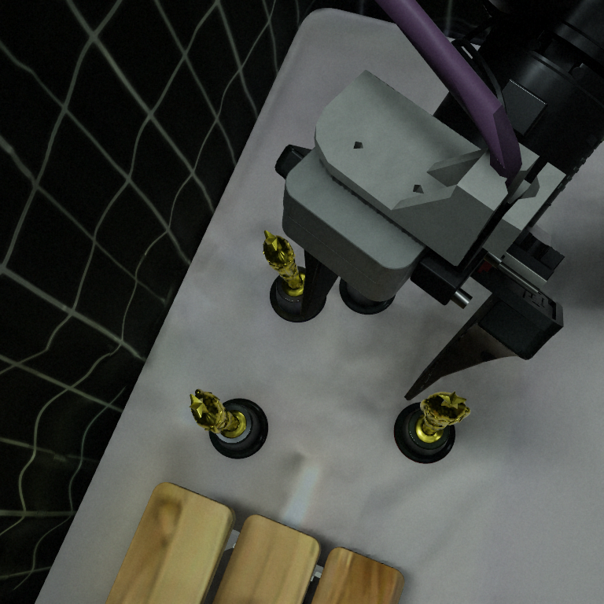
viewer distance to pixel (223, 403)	58.5 centimetres
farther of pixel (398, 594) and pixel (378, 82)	pixel (398, 594)
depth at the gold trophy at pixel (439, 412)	45.2 centimetres
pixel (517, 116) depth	23.2 centimetres
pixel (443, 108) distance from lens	25.9 centimetres
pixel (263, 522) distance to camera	46.5 centimetres
